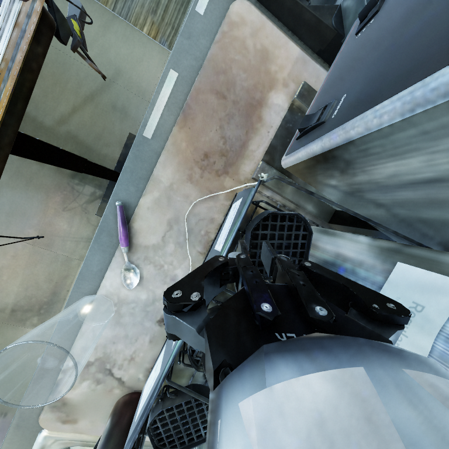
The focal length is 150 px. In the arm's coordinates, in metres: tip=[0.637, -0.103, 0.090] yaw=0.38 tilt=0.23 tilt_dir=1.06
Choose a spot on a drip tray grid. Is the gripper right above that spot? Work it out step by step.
Drip tray grid: pixel (277, 232)
Where the gripper would land: (227, 228)
Gap right in the picture ≈ 0.054 m
Gap up in the picture ≈ 0.013 m, after correcting for the viewing angle (in raw pixels, the point is below the landing spot)
Picture right, in the arm's axes = (cos(yaw), sin(yaw)) = (cos(0.38), sin(0.38)) = (0.929, 0.371)
Picture up, in the arm's axes = (-sin(yaw), cos(yaw)) = (-0.371, 0.929)
Move = gap right × picture right + gap up × picture up = 0.054 × (0.929, 0.371) + 0.013 × (-0.371, 0.929) = (0.045, 0.032) m
Target = tip + move = (0.637, -0.103) + (0.045, 0.032) = (0.682, -0.071) m
Length of the move = √(0.045² + 0.032²) = 0.055 m
Lined up (within 0.02 m)? 0.055 ≥ 0.02, so no
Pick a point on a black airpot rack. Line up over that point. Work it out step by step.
Black airpot rack: pixel (222, 238)
Where the gripper would land: (227, 228)
Gap right in the picture ≈ -0.022 m
Gap up in the picture ≈ -0.007 m
Picture right, in the arm's axes = (cos(yaw), sin(yaw)) = (cos(0.38), sin(0.38)) = (0.929, 0.371)
Picture up, in the arm's axes = (-sin(yaw), cos(yaw)) = (-0.371, 0.929)
Move = gap right × picture right + gap up × picture up = -0.022 × (0.929, 0.371) + (-0.007) × (-0.371, 0.929) = (-0.018, -0.015) m
Target = tip + move = (0.637, -0.103) + (-0.018, -0.015) = (0.619, -0.118) m
Length of the move = √((-0.018)² + (-0.015)²) = 0.023 m
Lined up before moving (within 0.02 m)? 0.023 ≥ 0.02, so no
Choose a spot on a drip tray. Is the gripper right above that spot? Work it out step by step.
Drip tray: pixel (251, 225)
Where the gripper would land: (227, 228)
Gap right in the picture ≈ 0.012 m
Gap up in the picture ≈ 0.021 m
Picture right, in the arm's axes = (cos(yaw), sin(yaw)) = (cos(0.38), sin(0.38)) = (0.929, 0.371)
Picture up, in the arm's axes = (-sin(yaw), cos(yaw)) = (-0.371, 0.929)
Move = gap right × picture right + gap up × picture up = 0.012 × (0.929, 0.371) + 0.021 × (-0.371, 0.929) = (0.003, 0.024) m
Target = tip + move = (0.637, -0.103) + (0.003, 0.024) = (0.640, -0.079) m
Length of the move = √(0.003² + 0.024²) = 0.024 m
Lined up (within 0.02 m)? 0.024 ≥ 0.02, so no
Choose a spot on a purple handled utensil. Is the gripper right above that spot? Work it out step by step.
Purple handled utensil: pixel (127, 276)
Where the gripper would land: (227, 228)
Gap right in the picture ≈ -0.197 m
Gap up in the picture ≈ -0.103 m
Picture right, in the arm's axes = (cos(yaw), sin(yaw)) = (cos(0.38), sin(0.38)) = (0.929, 0.371)
Picture up, in the arm's axes = (-sin(yaw), cos(yaw)) = (-0.371, 0.929)
Move = gap right × picture right + gap up × picture up = -0.197 × (0.929, 0.371) + (-0.103) × (-0.371, 0.929) = (-0.145, -0.169) m
Target = tip + move = (0.637, -0.103) + (-0.145, -0.169) = (0.492, -0.272) m
Length of the move = √((-0.145)² + (-0.169)²) = 0.223 m
Lined up (within 0.02 m)? 0.223 ≥ 0.02, so no
